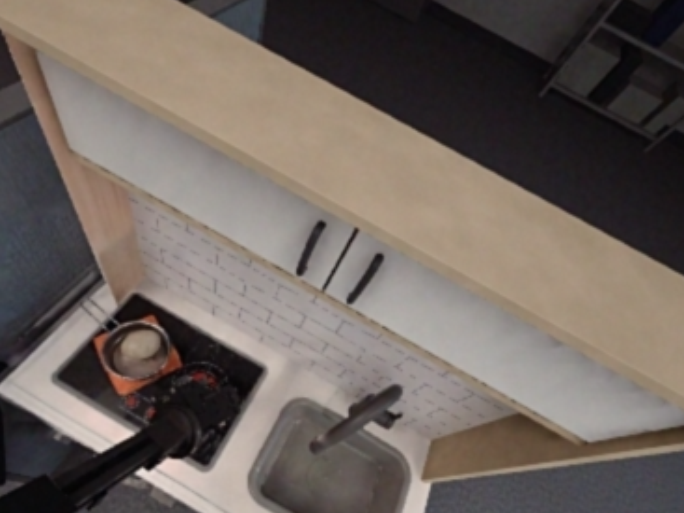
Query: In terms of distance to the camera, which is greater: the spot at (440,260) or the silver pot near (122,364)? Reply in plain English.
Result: The silver pot near (122,364) is deeper.
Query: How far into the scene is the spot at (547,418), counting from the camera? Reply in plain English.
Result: I'd estimate 13.5 inches.
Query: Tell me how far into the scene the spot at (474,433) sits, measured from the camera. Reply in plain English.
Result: Depth: 19.8 inches.
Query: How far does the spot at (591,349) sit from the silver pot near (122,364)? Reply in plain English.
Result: Around 22.2 inches, point to point.
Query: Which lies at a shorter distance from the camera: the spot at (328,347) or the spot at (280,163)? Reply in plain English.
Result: The spot at (280,163) is closer to the camera.
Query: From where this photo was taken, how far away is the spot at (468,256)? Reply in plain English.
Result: Looks like 8.9 inches.
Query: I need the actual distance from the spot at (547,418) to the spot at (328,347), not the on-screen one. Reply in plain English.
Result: About 11.2 inches, straight-line.
